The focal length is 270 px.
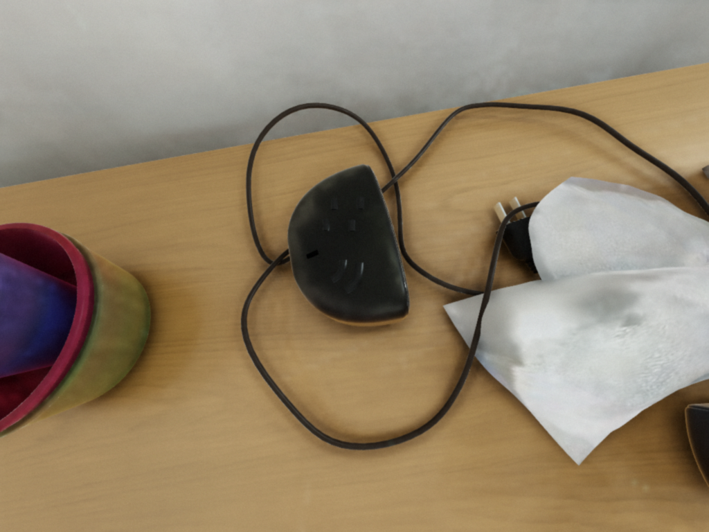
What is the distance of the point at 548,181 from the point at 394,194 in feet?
0.370

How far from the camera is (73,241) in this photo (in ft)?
0.533

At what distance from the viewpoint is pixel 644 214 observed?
15.8cm

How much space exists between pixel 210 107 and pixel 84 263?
171 millimetres

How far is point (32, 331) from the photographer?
146mm

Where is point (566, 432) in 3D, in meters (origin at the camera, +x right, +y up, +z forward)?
(0.117, -0.092, 0.152)

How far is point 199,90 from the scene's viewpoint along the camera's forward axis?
230mm

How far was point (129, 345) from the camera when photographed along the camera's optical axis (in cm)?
17.5

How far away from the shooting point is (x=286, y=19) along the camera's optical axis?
0.189m

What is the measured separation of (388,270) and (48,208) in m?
0.298

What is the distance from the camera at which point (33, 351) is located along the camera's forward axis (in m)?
0.151

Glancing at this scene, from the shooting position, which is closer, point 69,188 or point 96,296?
point 96,296

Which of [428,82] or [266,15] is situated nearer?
[266,15]

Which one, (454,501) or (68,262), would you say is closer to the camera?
(454,501)

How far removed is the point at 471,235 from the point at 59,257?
0.936 feet

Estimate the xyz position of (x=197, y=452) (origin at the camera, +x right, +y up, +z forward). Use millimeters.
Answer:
(-97, -116, 170)

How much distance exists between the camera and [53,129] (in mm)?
249
